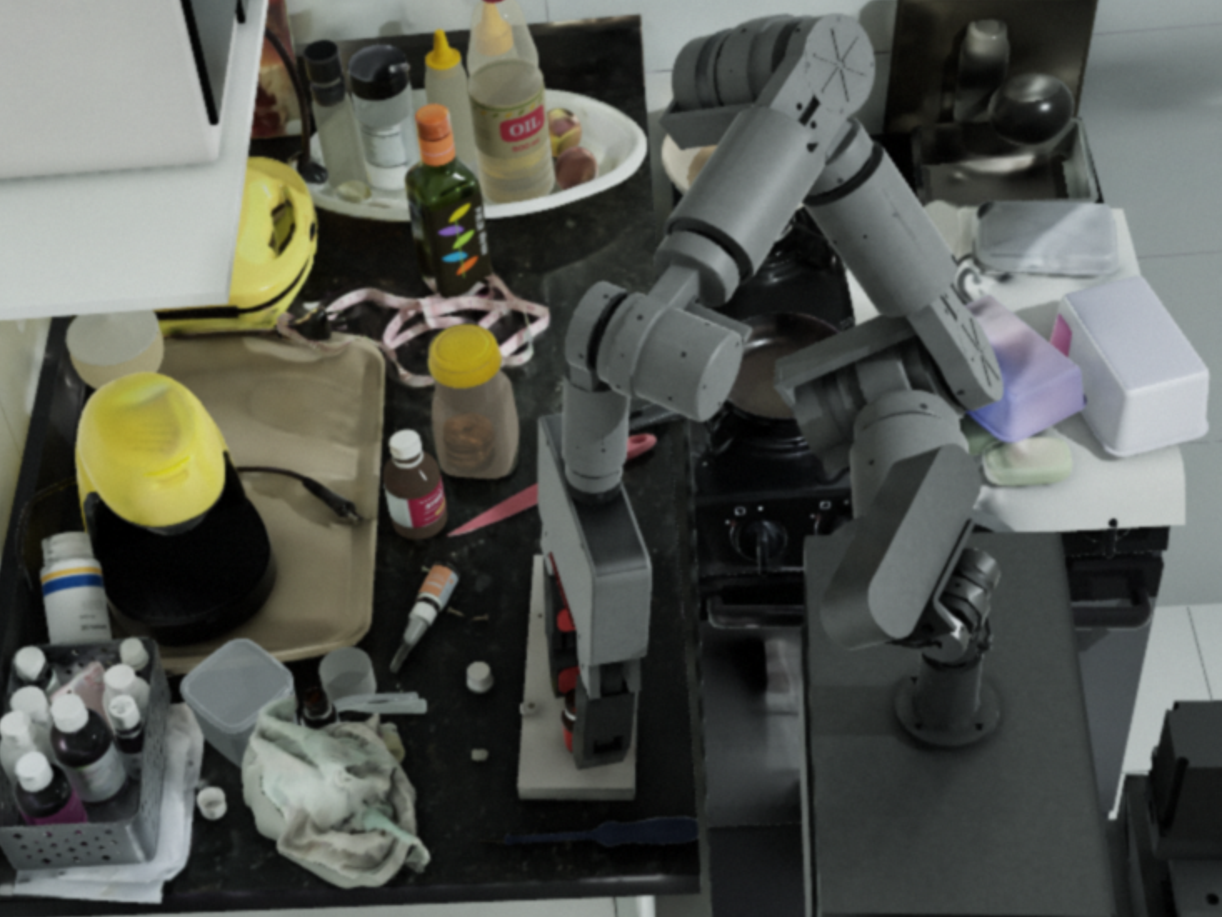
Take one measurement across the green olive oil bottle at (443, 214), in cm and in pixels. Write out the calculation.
Real size ≈ 8.0 cm
Opposite edges: (410, 220), (483, 208)
Apparent size = √((483 - 410)² + (220 - 208)²) = 74 px
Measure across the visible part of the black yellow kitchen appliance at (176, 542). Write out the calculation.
Real size ≈ 26.1 cm
Opposite edges: (112, 380), (215, 638)
Apparent size = √((215 - 112)² + (638 - 380)²) = 278 px
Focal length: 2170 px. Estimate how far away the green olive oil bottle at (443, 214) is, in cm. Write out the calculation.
Distance from the camera = focal length × real size / apparent size = 2170 × 8.0 / 74 = 234.6 cm
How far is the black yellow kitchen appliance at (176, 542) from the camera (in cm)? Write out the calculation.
Distance from the camera = focal length × real size / apparent size = 2170 × 26.1 / 278 = 203.7 cm
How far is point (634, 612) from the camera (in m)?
1.616
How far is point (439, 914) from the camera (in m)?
1.909
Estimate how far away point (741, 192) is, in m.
1.505
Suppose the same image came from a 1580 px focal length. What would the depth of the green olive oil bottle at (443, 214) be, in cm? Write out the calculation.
Distance from the camera = focal length × real size / apparent size = 1580 × 8.0 / 74 = 170.8 cm
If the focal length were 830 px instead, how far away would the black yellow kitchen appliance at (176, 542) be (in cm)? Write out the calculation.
Distance from the camera = focal length × real size / apparent size = 830 × 26.1 / 278 = 77.9 cm
